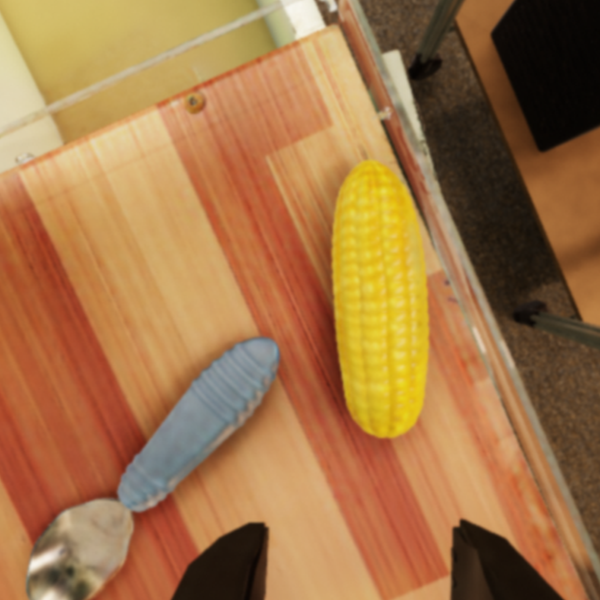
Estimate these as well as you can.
forward gap from the jaw tips along the approach axis to the blue handled metal spoon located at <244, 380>	2.1 inches
forward gap from the jaw tips along the approach axis to the yellow corn cob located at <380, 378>	1.4 inches
forward gap from the jaw tips along the approach axis to point <391, 216>	1.4 inches
forward gap from the jaw tips along the approach axis to point <161, 428>	2.0 inches
the yellow corn cob horizontal offset from tool tip	Right by 0.4 inches
Image vertical correction to aim the fingers at the yellow corn cob	Up
